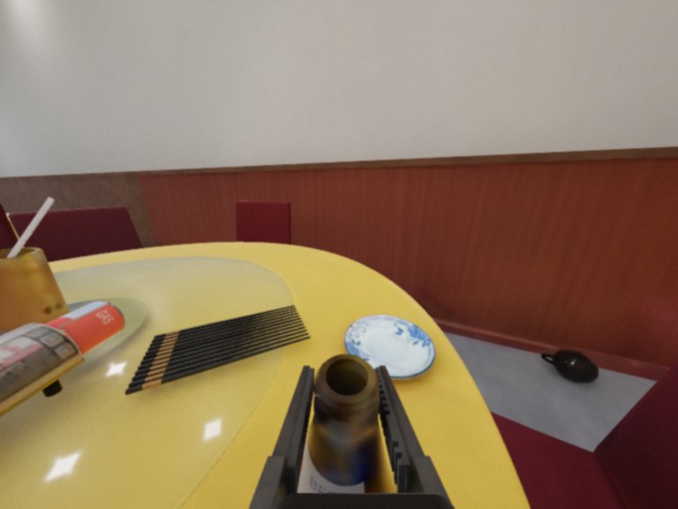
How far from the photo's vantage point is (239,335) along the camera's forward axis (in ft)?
1.33

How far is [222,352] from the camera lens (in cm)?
36.0

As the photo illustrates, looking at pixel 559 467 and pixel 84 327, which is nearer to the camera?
pixel 84 327

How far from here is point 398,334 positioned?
0.43m

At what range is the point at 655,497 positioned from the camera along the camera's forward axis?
0.36 m

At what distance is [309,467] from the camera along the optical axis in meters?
0.09

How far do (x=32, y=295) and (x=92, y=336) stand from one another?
0.19m

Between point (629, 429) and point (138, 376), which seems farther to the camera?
point (629, 429)

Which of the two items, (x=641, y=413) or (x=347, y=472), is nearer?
(x=347, y=472)

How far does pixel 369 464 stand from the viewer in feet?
0.28

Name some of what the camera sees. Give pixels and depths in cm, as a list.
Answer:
- chopstick (185, 360): 34.4 cm
- portable gas stove (35, 346): 26.8 cm

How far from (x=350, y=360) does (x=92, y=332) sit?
451mm

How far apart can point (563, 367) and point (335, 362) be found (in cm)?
172.8

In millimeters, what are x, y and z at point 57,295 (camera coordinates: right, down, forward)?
(-556, 81, 416)

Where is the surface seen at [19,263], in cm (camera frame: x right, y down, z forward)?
(-55.1, 1.6, 36.3)

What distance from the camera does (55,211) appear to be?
3.435 ft

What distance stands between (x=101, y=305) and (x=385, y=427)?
49.3 centimetres

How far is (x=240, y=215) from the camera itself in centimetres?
152.1
